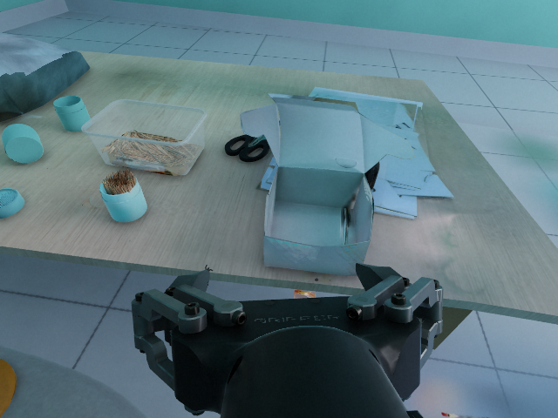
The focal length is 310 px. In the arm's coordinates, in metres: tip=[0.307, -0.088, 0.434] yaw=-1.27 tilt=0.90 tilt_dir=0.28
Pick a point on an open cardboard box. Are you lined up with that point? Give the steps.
Open cardboard box: pixel (315, 219)
Spot straight below the gripper: (271, 414)
Gap right in the image ≈ 0.067 m
Gap up in the image ≈ 0.185 m
Image right, in the arm's axes = (cos(yaw), sin(yaw)) = (cos(-1.27), sin(-1.27)) = (0.296, -0.955)
Image up, in the arm's axes = (-sin(yaw), cos(yaw)) = (0.955, 0.296)
Move = gap right × image right + gap up × image up = 0.067 × (0.296, -0.955) + 0.185 × (0.955, 0.296) = (0.197, -0.009) m
New position = tip + move = (0.307, -0.088) + (0.197, -0.009) = (0.504, -0.097) m
Length of the move = √(0.197² + (-0.009)²) = 0.197 m
Lined up (within 0.02 m)? 0.197 ≥ 0.02, so no
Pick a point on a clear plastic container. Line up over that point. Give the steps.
Clear plastic container: pixel (182, 124)
Spot straight below the gripper: (271, 414)
Gap right in the image ≈ -0.157 m
Gap up in the image ≈ 0.394 m
Image right, in the arm's axes = (cos(yaw), sin(yaw)) = (cos(-1.27), sin(-1.27)) = (0.296, -0.955)
Image up, in the arm's axes = (-sin(yaw), cos(yaw)) = (0.955, 0.296)
Move = gap right × image right + gap up × image up = -0.157 × (0.296, -0.955) + 0.394 × (0.955, 0.296) = (0.330, 0.267) m
New position = tip + move = (0.307, -0.088) + (0.330, 0.267) = (0.637, 0.179) m
Length of the move = √(0.330² + 0.267²) = 0.424 m
Lined up to begin with (within 0.02 m)? 0.424 ≥ 0.02, so no
